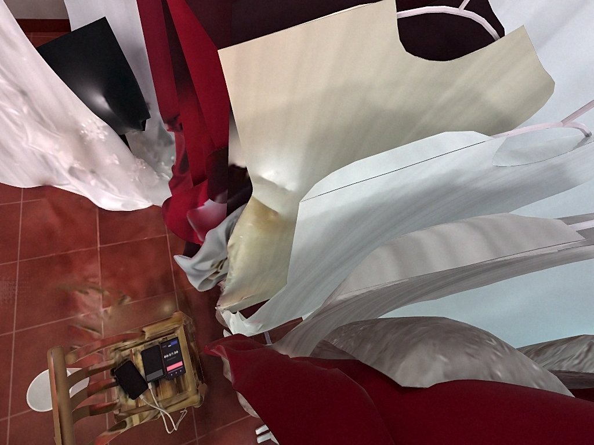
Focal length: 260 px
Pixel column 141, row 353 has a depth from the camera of 1149 millimeters.
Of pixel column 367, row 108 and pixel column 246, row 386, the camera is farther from pixel column 367, row 108.
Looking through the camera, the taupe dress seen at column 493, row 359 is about 170 millimeters away.
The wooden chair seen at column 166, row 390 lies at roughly 1144 millimeters from the camera.
